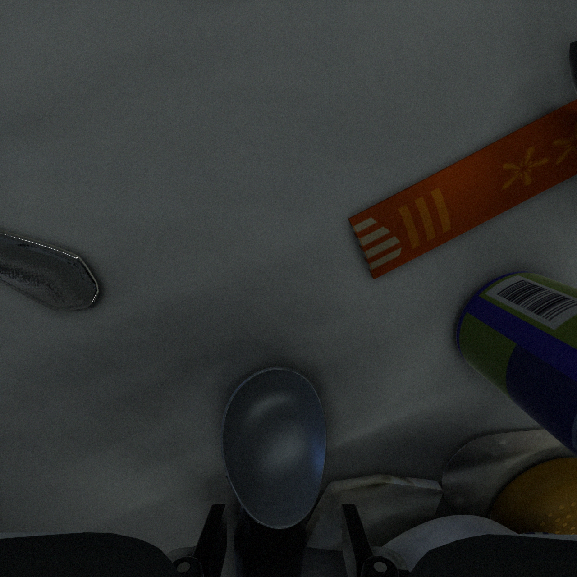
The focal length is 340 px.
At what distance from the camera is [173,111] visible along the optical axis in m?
0.11

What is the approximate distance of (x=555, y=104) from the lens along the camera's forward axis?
5.12 inches

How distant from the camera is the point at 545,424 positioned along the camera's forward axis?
0.384 ft

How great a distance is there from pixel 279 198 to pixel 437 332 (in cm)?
9.6

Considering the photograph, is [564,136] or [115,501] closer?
[564,136]

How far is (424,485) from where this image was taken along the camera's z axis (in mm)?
186

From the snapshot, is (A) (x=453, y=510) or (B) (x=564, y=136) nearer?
(B) (x=564, y=136)

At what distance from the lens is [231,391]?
15.1 centimetres

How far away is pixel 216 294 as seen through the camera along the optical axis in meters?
0.14

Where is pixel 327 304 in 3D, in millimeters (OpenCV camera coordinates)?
(17, 7, 144)

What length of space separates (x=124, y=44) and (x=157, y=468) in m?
0.17

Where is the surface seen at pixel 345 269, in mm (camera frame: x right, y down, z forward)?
(23, -8, 140)

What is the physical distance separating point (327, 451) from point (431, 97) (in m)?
0.16

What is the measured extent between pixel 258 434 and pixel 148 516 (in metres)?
0.08

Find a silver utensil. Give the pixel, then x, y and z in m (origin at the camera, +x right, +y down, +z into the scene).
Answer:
(66, 275), at (-0.078, -0.005, 0.120)

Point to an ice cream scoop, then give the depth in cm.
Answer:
(291, 417), 15.4 cm

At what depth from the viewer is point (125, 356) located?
0.451 feet

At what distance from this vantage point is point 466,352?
0.15 meters

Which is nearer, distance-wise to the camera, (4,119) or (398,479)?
(4,119)
